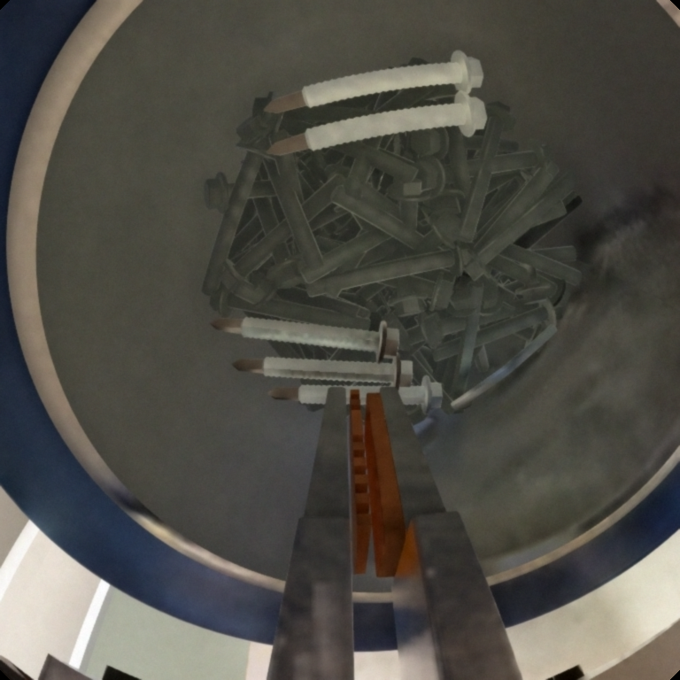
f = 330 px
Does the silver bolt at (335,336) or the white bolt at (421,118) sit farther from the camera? The silver bolt is further away.
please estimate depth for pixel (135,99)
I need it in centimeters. 3.5 centimeters.
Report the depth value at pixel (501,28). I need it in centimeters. Depth: 4.2 centimeters.
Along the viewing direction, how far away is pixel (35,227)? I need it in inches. It's 0.9 inches away.
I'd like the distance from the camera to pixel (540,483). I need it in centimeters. Estimated at 7.6 centimeters.
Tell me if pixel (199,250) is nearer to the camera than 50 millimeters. no
